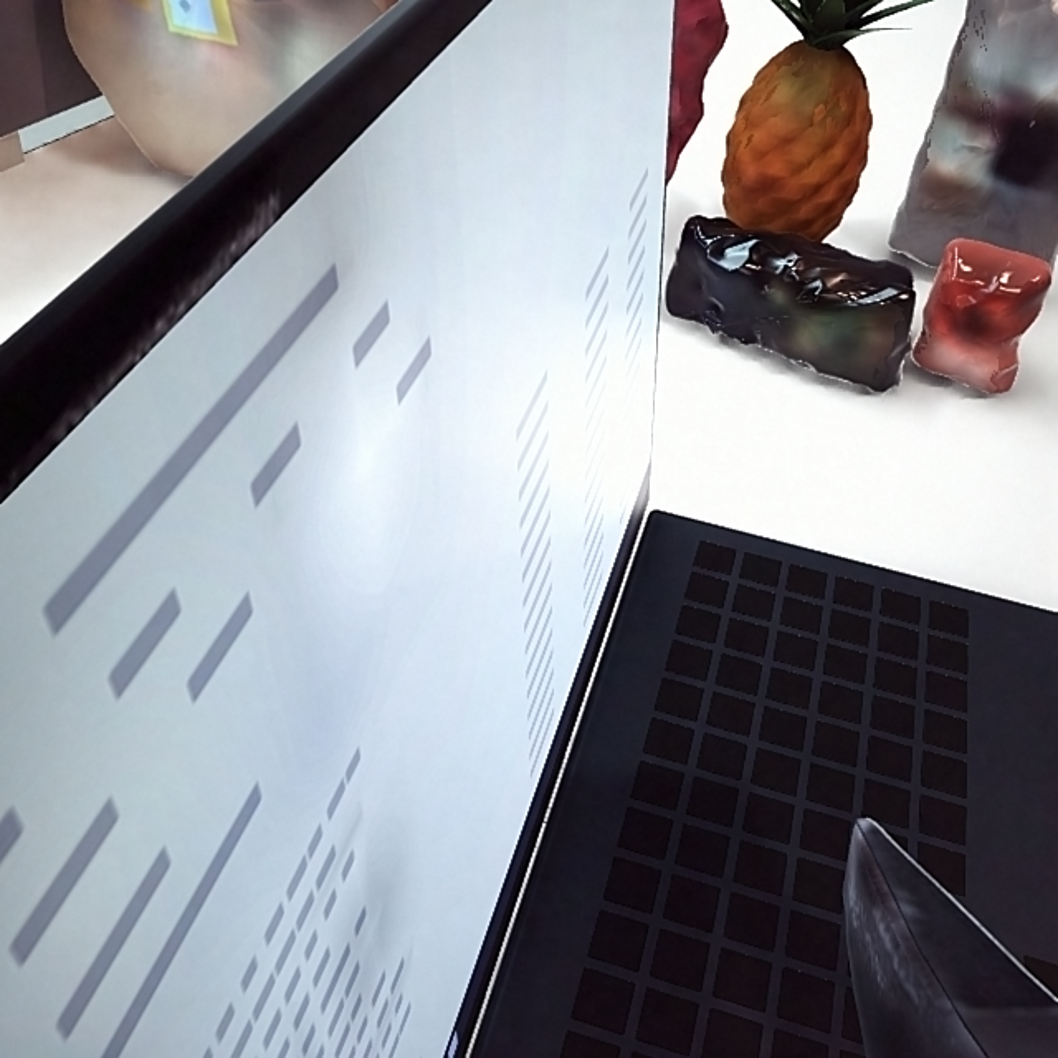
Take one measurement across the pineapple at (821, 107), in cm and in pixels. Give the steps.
True span ≈ 6.7 cm
Endpoints: (752, 80), (872, 127)
Span in pixels = √((872 - 752)² + (127 - 80)²) = 129 px
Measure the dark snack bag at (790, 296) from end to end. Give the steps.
True span ≈ 12.2 cm
Endpoints: (674, 259), (912, 335)
Span in pixels = √((912 - 674)² + (335 - 259)²) = 250 px
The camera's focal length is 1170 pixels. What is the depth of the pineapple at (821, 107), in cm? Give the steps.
Distance from the camera = focal length × true span / span in pixels = 1170 × 6.7 / 129 = 60.8 cm
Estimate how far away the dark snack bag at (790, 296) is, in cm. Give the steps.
Distance from the camera = focal length × true span / span in pixels = 1170 × 12.2 / 250 = 57.1 cm
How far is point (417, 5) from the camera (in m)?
0.162
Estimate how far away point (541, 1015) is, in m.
0.315
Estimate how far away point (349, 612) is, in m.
0.171
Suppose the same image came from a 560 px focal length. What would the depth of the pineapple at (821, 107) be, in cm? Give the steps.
Distance from the camera = focal length × true span / span in pixels = 560 × 6.7 / 129 = 29.1 cm
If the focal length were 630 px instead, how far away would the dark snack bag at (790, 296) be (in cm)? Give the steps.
Distance from the camera = focal length × true span / span in pixels = 630 × 12.2 / 250 = 30.7 cm
